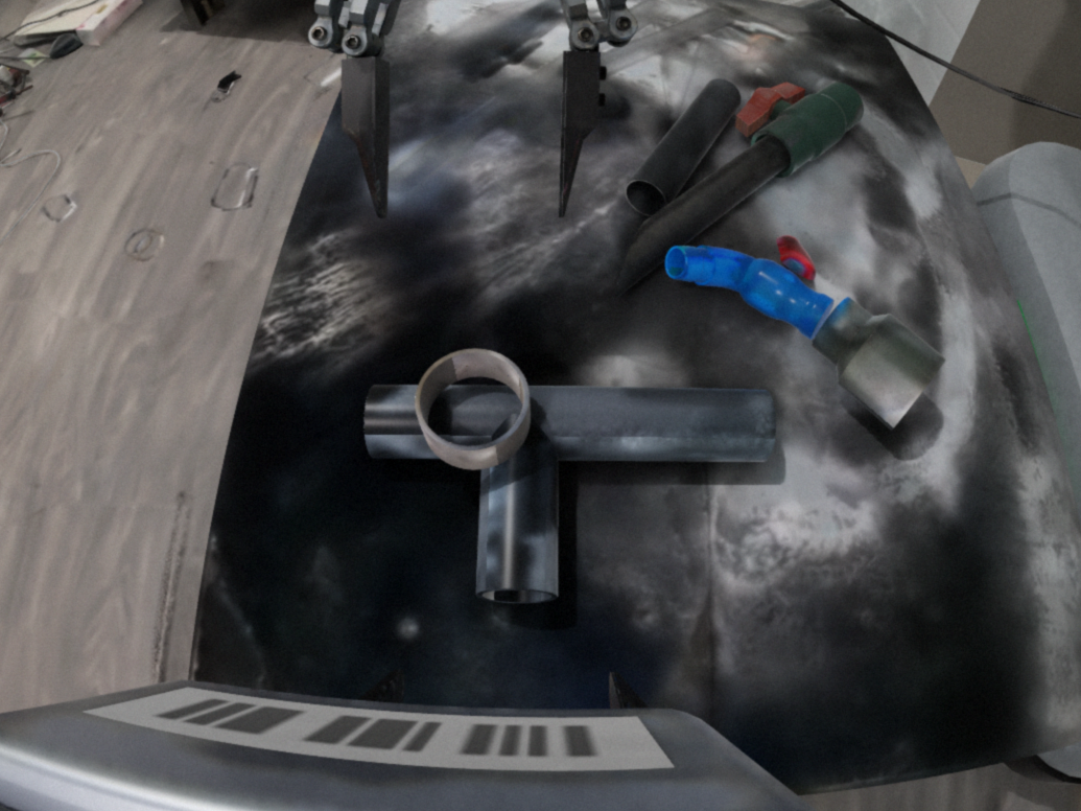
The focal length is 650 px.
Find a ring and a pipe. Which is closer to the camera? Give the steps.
Ring: at (445, 366), depth ≈ 25.4 cm
Pipe: at (769, 151), depth ≈ 34.0 cm
Depths: 25.4 < 34.0
Closer to the camera: ring
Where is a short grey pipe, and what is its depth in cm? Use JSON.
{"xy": [717, 101], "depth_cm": 36.1}
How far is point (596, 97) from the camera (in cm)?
19.7
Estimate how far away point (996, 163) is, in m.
0.451
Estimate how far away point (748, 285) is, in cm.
30.9
